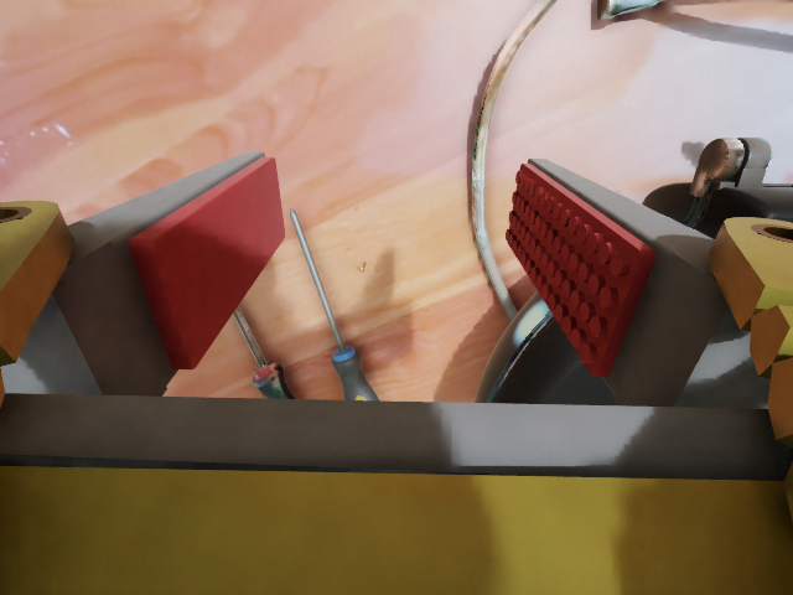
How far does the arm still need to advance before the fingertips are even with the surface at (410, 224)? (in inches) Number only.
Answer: 5.2
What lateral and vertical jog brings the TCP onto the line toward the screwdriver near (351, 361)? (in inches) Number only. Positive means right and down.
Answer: (-1.2, 5.6)
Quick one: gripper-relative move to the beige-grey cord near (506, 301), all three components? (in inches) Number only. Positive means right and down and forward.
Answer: (2.8, 3.9, 4.4)
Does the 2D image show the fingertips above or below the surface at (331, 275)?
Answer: above
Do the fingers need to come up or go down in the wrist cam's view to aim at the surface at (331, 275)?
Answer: down
